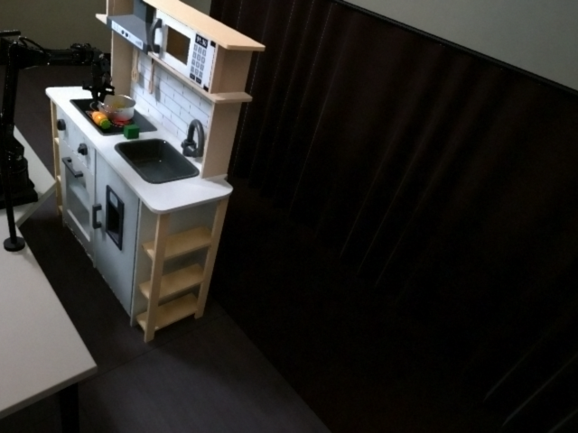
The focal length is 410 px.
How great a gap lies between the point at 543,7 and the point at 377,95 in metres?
0.72

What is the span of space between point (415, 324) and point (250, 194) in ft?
3.51

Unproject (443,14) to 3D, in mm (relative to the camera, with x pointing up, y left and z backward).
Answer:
(919, -703, -1886)

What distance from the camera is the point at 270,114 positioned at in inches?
81.07

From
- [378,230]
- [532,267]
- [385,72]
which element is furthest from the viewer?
[378,230]

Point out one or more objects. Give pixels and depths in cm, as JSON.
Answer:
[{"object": "faucet", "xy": [201, 139], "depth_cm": 116.0}, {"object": "oven door", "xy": [77, 218], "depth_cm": 154.1}, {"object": "microwave", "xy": [182, 55], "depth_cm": 109.3}, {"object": "cabinet door", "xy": [113, 266], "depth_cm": 134.8}]

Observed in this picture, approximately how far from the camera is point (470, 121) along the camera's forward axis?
55.43 inches

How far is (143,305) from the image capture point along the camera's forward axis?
134.4 cm

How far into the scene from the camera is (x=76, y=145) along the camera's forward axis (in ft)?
4.37

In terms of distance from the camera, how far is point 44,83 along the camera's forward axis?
2704 mm

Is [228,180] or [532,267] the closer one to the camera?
[532,267]

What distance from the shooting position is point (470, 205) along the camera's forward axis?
1464 millimetres

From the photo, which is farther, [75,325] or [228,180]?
[228,180]

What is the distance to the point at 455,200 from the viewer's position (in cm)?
153.6

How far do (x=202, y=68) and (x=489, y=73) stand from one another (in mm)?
936

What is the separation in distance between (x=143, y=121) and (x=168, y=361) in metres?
0.81

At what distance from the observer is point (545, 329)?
1364 millimetres

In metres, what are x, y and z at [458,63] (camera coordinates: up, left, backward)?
(0.527, -0.582, -1.429)
